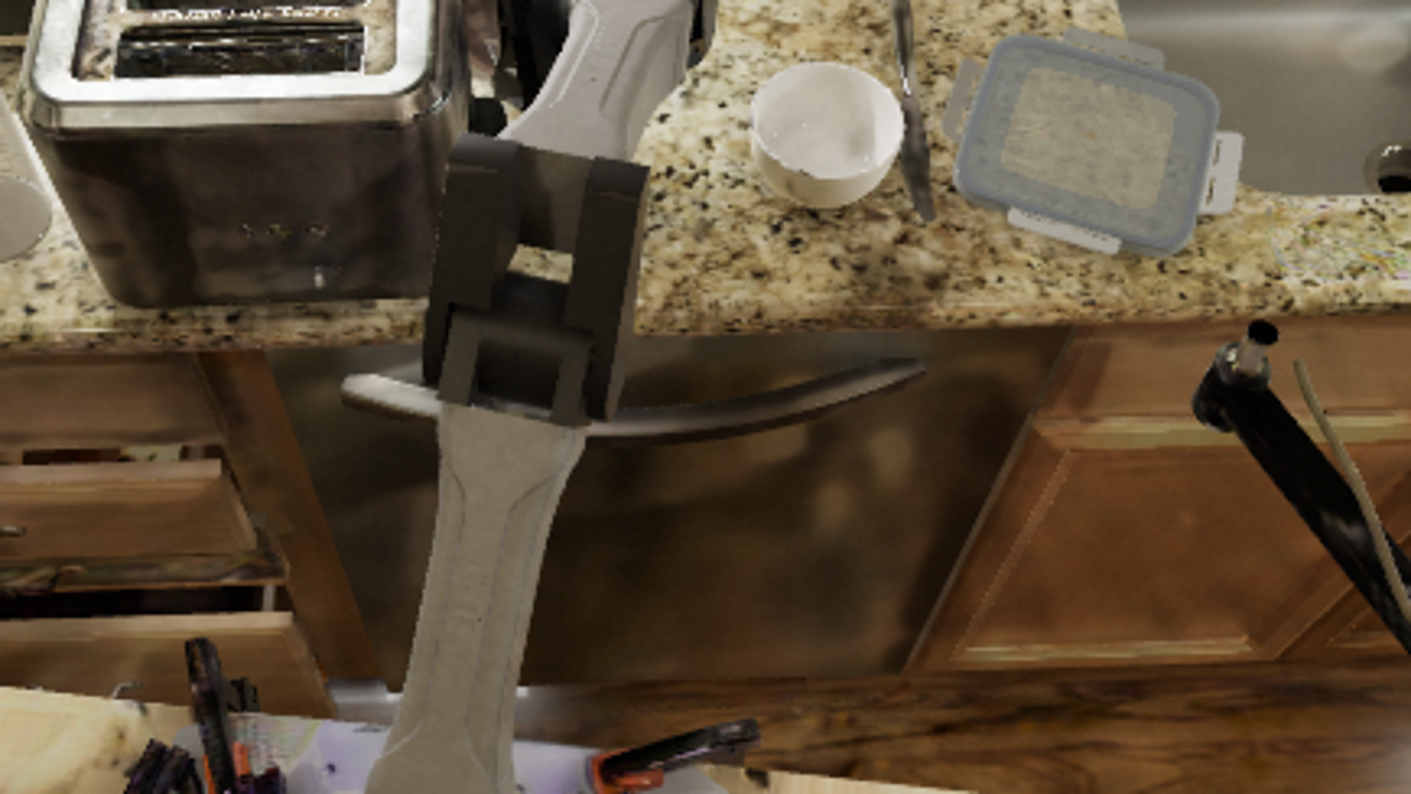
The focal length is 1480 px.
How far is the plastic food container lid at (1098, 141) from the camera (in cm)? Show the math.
Actual size ≈ 21.1 cm
Edges: (949, 97), (1235, 182)
Size in pixels = √((1235 - 949)² + (182 - 97)²) = 298 px
Depth = focal length · actual size / size in pixels = 1480 · 21.1 / 298 = 104.8 cm
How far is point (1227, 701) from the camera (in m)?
1.82
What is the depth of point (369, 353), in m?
1.08
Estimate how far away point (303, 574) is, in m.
1.46
